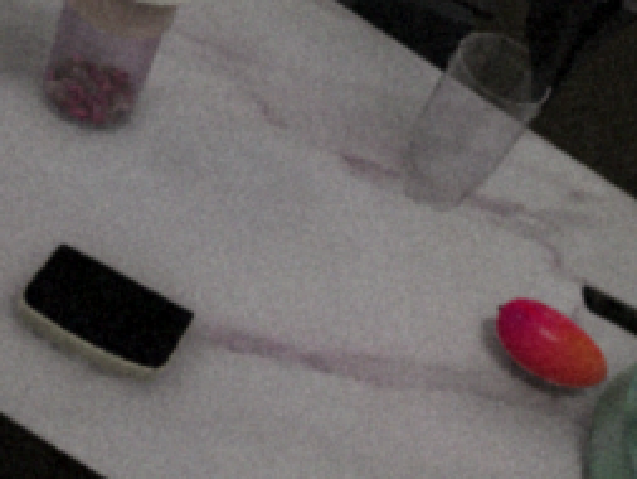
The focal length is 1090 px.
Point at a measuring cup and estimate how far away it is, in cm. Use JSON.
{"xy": [487, 69], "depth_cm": 96.3}
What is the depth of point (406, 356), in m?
0.92
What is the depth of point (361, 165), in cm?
104.1
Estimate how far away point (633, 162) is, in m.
2.57
